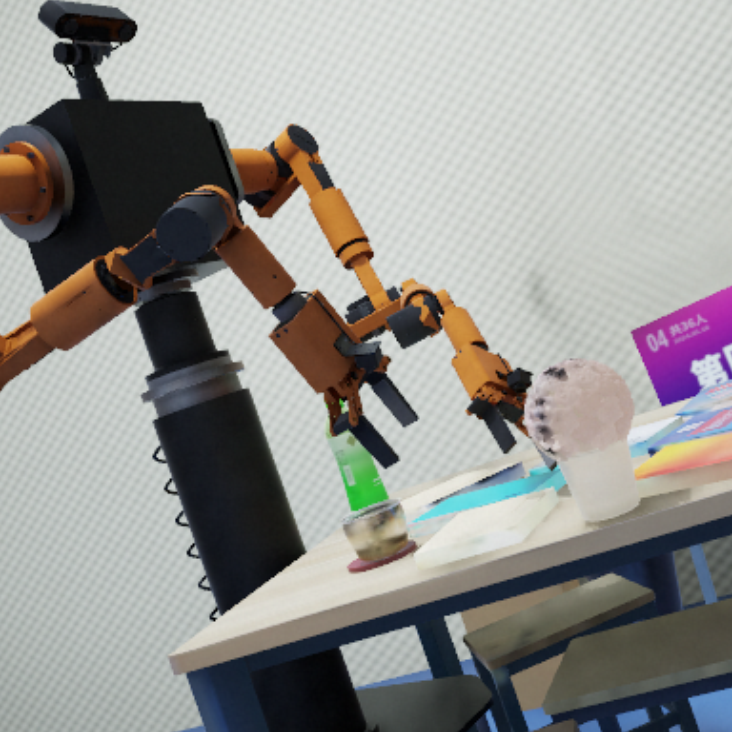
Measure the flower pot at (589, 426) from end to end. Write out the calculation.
Real span ≈ 17.4 cm
Edge pixels: (576, 358), (586, 520)
Span in the image = √((586 - 576)² + (520 - 358)²) = 162 px
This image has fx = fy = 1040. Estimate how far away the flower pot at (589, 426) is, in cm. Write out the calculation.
Distance from the camera = focal length · real span / span in the image = 1040 · 17.4 / 162 = 111.7 cm
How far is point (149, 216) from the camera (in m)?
1.55
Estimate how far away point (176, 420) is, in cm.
157.1
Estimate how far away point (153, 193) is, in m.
1.57
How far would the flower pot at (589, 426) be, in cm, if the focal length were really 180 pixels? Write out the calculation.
Distance from the camera = focal length · real span / span in the image = 180 · 17.4 / 162 = 19.3 cm
